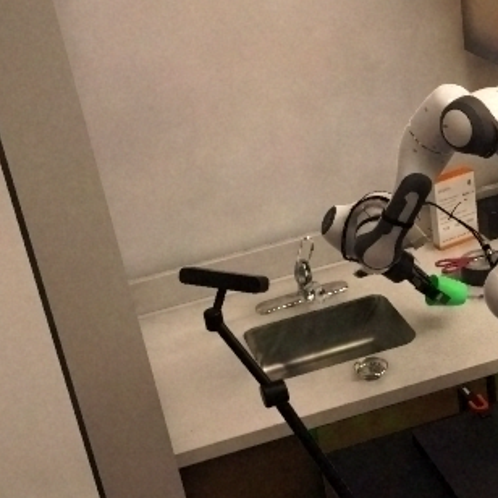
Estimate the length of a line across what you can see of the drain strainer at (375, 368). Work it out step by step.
Real size ≈ 7.5 cm
Edge pixels: (354, 368), (388, 368)
Size in pixels = 388 - 354 = 34 px
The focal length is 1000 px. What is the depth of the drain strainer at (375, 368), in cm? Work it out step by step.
Distance = focal length * real size / size in pixels = 1000 * 7.5 / 34 = 220.6 cm
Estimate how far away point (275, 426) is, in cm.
209.9
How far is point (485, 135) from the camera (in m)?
1.75
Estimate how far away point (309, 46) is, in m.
2.48
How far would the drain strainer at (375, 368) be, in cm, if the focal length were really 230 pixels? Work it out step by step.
Distance = focal length * real size / size in pixels = 230 * 7.5 / 34 = 50.7 cm
